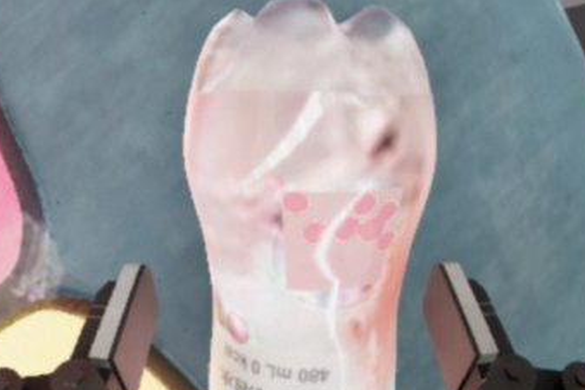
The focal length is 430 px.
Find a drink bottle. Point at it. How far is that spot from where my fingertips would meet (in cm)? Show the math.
Where the fingertips would meet: at (291, 275), depth ≈ 13.2 cm
Drink bottle: at (325, 199), depth ≈ 8.8 cm
Forward = object depth - fingertip depth = 8.8 - 13.2 = -4.4 cm
Right of the fingertips ≈ 0.5 cm
Down from the fingertips ≈ -2.8 cm
Distance = sqrt(forward^2 + right^2 + down^2) = sqrt((-4.4)^2 + 0.5^2 + (-2.8)^2) = 5.2 cm
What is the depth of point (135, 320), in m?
0.108
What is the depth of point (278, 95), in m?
0.086
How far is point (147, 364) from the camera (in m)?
0.165
